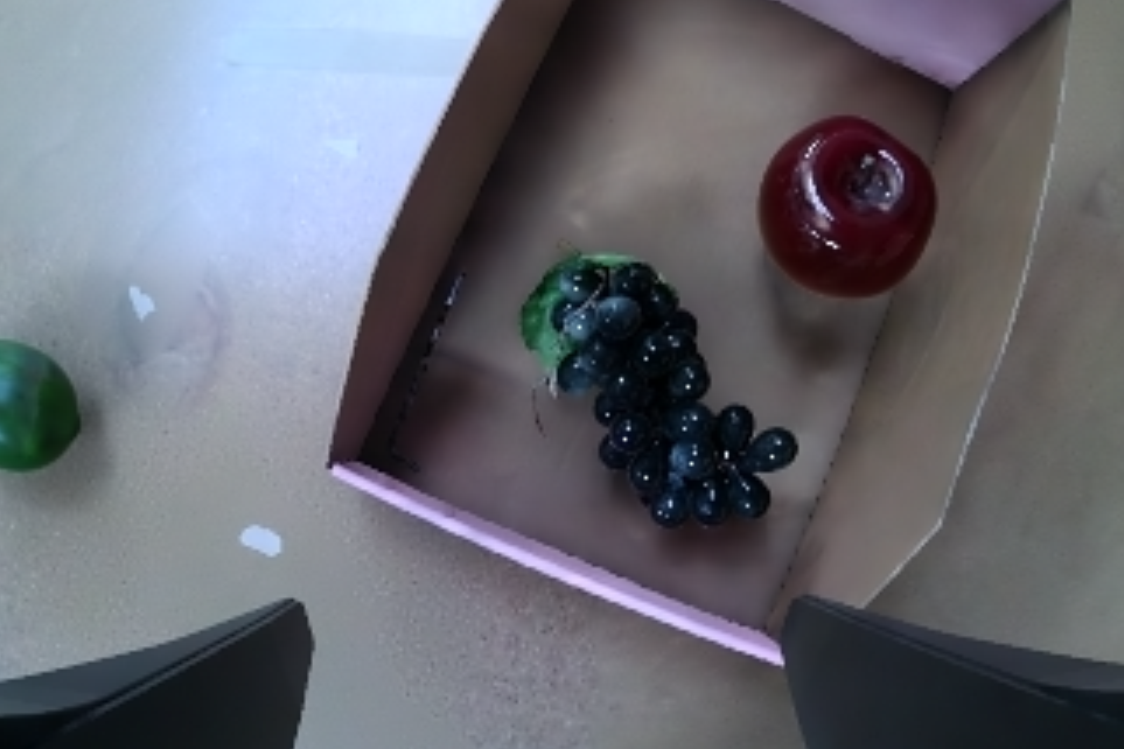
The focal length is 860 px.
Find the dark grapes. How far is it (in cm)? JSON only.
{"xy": [607, 316], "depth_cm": 32.4}
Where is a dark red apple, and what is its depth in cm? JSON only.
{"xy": [884, 204], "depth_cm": 31.1}
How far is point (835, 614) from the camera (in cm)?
10.6
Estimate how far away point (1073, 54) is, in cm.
41.1
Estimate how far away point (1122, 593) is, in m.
0.378
